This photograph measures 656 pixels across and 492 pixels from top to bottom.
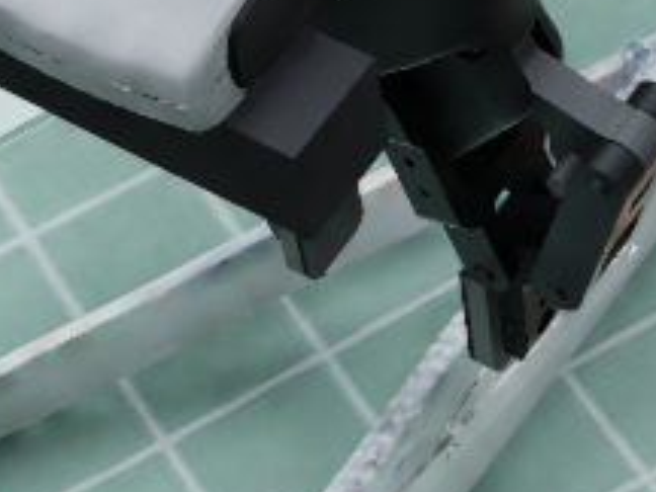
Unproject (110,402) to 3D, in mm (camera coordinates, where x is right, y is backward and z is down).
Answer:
(-56, -874, 40)

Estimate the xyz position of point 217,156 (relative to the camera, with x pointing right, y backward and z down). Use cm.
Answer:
(-2.0, -60.1, -1.6)

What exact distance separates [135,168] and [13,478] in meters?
0.10

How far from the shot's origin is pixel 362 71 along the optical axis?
594mm

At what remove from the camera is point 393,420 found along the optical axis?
79.2cm

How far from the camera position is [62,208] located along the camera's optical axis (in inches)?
35.83

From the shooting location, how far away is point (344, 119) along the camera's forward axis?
0.59 metres

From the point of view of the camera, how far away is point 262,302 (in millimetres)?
866

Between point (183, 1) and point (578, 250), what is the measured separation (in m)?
0.14

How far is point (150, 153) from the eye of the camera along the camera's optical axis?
0.62m

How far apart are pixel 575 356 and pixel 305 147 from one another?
0.956 ft

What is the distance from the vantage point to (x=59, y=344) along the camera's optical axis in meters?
0.85

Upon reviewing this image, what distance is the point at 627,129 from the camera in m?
0.67

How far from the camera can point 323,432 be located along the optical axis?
2.827 ft

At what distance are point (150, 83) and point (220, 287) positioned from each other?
28.1cm

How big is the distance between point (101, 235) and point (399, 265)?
0.08 m

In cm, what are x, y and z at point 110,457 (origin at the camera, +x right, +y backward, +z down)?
(-5.5, -86.4, 5.4)
